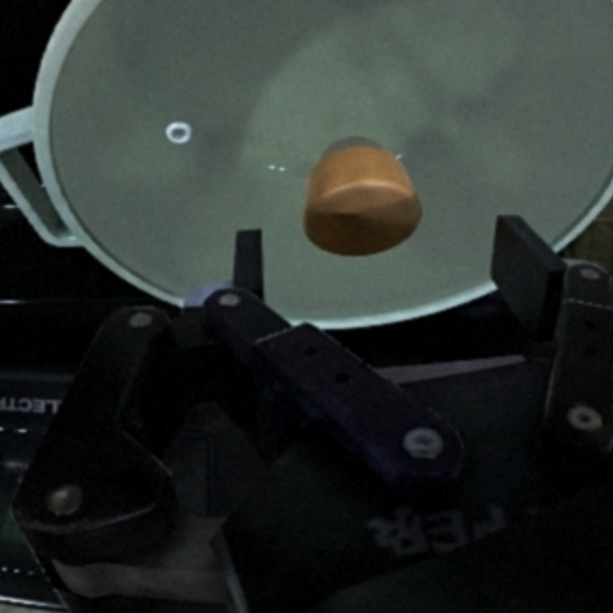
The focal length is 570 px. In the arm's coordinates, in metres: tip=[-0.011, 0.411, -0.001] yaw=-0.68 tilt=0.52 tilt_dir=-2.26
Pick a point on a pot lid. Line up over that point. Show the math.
Pot lid: at (341, 128)
Where the gripper would land: (357, 135)
Gap right in the picture ≈ -0.006 m
Gap up in the picture ≈ 0.003 m
Picture right, in the arm's axes = (cos(yaw), sin(yaw)) = (cos(-0.68), sin(-0.68)) = (0.778, -0.629)
Picture up, in the arm's axes = (-sin(yaw), cos(yaw)) = (0.629, 0.778)
Move = gap right × picture right + gap up × picture up = -0.006 × (0.778, -0.629) + 0.003 × (0.629, 0.778) = (-0.003, 0.006) m
Goal = tip + move = (-0.011, 0.411) + (-0.003, 0.006) = (-0.014, 0.417) m
Length of the move = √((-0.003)² + 0.006²) = 0.007 m
Already lined up (within 0.02 m)? 0.007 < 0.02, so yes
